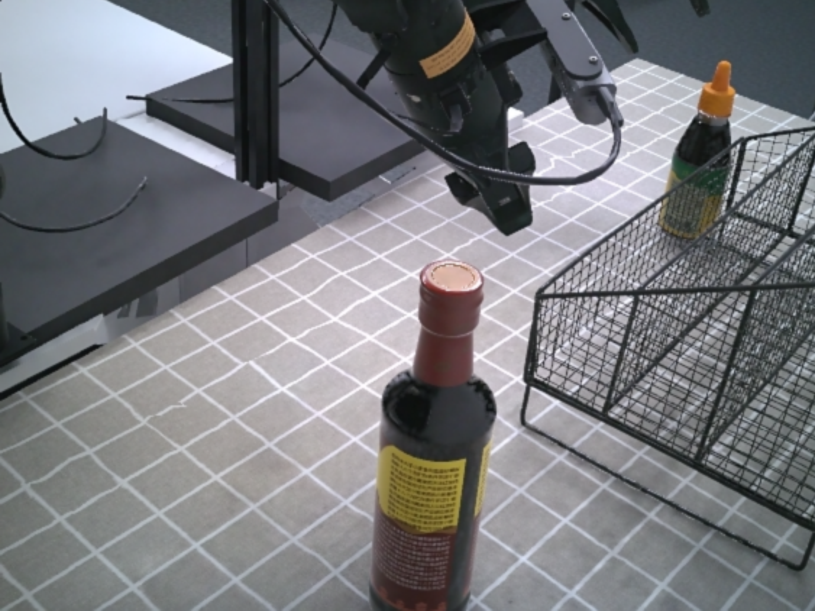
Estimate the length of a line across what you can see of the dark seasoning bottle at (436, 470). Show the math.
Physical size ≈ 6.1 cm
Edges: (376, 466), (487, 474)
Apparent size = √((487 - 376)² + (474 - 466)²) = 111 px
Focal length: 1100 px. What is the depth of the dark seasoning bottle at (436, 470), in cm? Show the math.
Depth = focal length × physical size / apparent size = 1100 × 6.1 / 111 = 60.5 cm
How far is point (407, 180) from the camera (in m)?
1.180
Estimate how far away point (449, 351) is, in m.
0.554
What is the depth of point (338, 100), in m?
1.182
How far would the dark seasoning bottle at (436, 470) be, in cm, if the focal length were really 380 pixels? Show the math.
Depth = focal length × physical size / apparent size = 380 × 6.1 / 111 = 20.9 cm
